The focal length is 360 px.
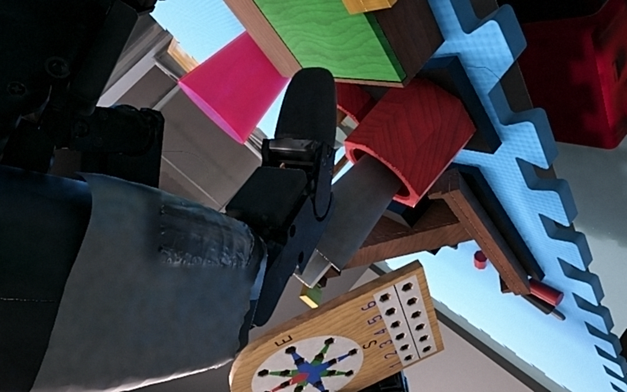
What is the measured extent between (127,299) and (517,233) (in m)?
0.288

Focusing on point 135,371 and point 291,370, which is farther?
point 291,370

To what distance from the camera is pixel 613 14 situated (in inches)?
11.26

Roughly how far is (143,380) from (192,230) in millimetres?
29

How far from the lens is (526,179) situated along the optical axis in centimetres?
22.3

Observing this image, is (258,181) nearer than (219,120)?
Yes

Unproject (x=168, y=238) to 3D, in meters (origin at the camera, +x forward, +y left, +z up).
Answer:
(0.068, 0.027, -0.008)

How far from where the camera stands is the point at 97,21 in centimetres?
7.5

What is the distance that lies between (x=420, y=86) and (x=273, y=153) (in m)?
0.096

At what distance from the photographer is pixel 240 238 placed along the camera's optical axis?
0.086m

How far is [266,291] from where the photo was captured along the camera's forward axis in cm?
10.2

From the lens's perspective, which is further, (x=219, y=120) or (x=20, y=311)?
(x=219, y=120)

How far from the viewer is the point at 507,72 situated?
19.1 cm

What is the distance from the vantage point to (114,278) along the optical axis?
0.061 m

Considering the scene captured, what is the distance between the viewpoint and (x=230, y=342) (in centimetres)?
8.5

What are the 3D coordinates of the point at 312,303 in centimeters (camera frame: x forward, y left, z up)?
(38.0, 0.1, -11.3)

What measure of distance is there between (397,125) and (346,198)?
0.149ft

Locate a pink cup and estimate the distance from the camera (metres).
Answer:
(252, 85), 0.287 metres
